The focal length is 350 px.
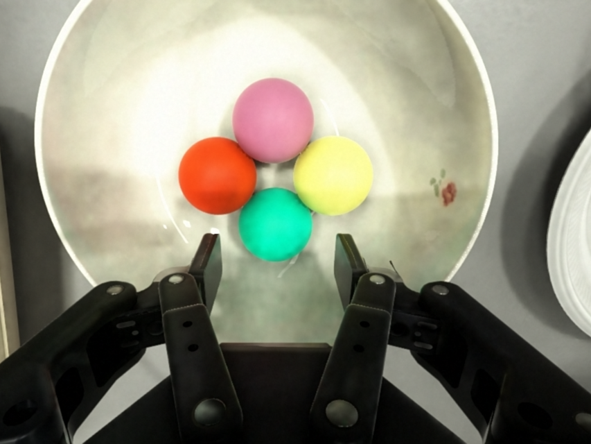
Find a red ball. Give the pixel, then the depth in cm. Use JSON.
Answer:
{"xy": [210, 171], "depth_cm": 16.0}

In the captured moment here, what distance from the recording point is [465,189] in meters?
0.152

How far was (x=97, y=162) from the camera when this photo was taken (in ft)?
0.515

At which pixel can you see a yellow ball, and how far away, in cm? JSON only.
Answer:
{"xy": [339, 182], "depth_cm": 16.1}

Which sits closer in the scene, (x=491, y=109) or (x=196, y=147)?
(x=491, y=109)

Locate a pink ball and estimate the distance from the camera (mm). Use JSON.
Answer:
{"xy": [265, 111], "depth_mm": 151}

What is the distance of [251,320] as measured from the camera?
0.190 metres

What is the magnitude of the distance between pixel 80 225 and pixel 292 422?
127mm

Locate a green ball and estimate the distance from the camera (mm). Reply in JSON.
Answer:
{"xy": [280, 227], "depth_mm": 171}

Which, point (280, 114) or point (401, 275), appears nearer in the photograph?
point (280, 114)

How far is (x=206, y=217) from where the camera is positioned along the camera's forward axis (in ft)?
0.666

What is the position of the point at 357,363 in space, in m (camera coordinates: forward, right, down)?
(0.079, 0.014, 0.031)

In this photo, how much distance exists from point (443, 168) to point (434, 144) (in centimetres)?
1.2

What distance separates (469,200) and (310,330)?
0.098 meters

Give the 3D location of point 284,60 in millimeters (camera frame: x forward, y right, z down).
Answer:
(173, -6, -79)

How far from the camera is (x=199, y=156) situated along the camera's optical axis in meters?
0.162

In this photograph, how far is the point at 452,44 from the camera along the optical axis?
12.5 centimetres

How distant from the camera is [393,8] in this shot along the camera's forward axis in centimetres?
13.2

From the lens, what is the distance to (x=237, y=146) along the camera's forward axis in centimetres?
17.1

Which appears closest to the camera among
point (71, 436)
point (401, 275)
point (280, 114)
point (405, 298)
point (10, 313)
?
point (71, 436)

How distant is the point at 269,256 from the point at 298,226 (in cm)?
2.2
